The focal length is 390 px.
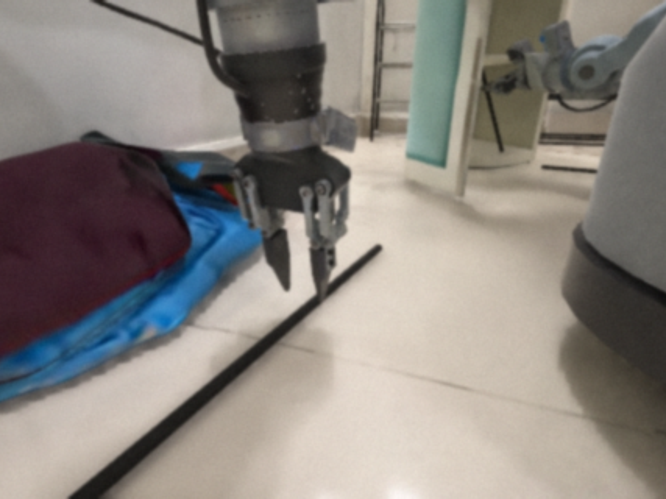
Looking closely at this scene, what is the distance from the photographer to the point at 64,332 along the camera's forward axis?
0.853 ft

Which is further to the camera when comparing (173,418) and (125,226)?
(125,226)

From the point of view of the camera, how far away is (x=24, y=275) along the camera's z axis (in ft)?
0.86

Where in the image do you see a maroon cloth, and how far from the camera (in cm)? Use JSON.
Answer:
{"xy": [92, 215], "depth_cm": 31.3}

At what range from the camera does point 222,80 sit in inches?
8.94

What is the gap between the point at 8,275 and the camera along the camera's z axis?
0.26m

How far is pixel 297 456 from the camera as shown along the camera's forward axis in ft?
0.72

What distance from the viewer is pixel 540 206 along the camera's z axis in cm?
71.5

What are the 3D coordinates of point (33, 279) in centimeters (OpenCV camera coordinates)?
(-21.5, 2.2, 26.3)

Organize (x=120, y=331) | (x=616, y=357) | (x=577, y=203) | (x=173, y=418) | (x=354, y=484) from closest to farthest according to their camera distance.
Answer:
(x=354, y=484) → (x=173, y=418) → (x=120, y=331) → (x=616, y=357) → (x=577, y=203)

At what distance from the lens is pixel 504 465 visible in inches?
8.66

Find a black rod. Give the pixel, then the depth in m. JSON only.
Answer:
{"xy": [158, 432], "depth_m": 0.219}

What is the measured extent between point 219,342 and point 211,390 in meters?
0.07

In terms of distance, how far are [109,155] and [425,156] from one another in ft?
1.96

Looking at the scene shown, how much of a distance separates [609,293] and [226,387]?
25.0 cm

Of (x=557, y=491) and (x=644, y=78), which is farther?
(x=644, y=78)

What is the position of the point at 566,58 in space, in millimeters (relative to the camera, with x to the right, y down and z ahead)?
(456, -375, 789)

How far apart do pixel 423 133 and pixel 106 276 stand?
680mm

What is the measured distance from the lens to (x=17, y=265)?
0.863 ft
